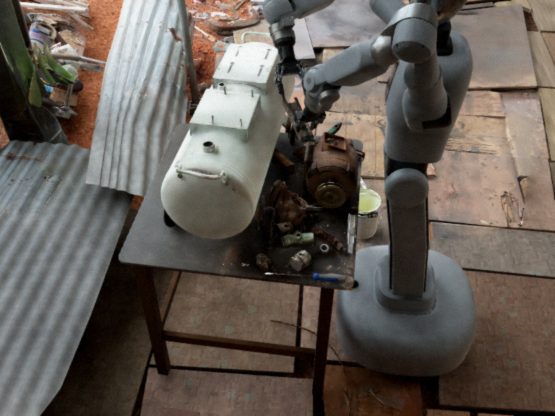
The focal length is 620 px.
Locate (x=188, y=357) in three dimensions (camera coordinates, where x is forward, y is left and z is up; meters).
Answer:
(2.576, 0.372, -0.622)

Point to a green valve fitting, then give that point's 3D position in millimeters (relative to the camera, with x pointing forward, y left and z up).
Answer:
[309,237], at (2035, -106, -99)

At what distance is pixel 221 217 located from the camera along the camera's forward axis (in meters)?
1.835

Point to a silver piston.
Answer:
(299, 263)

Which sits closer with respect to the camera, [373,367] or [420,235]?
[420,235]

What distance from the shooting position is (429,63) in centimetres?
141.0

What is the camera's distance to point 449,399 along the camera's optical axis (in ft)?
8.040

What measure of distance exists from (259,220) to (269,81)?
1.608ft

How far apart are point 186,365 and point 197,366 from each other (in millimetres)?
48

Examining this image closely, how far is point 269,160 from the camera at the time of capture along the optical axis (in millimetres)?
2015

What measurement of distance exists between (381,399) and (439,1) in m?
1.543

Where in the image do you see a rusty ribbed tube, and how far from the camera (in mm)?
(340,248), 2017 mm

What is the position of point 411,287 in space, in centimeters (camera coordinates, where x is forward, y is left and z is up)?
(235.6, -51.1, -30.4)

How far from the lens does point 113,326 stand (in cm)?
269.5

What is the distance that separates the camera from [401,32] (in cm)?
134.2

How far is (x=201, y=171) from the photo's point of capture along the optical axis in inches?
69.30

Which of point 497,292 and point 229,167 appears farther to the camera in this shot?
point 497,292

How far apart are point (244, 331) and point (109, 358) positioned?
1.881 feet

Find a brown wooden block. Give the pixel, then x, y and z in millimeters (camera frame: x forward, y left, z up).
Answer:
(287,170), at (2295, -39, 138)

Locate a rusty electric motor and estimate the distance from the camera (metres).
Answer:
[326,172], 2.091 metres

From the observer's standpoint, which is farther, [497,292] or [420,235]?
[497,292]

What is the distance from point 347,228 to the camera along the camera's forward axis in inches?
82.97

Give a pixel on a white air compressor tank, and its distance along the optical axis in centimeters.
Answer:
(217, 136), 187.0 centimeters
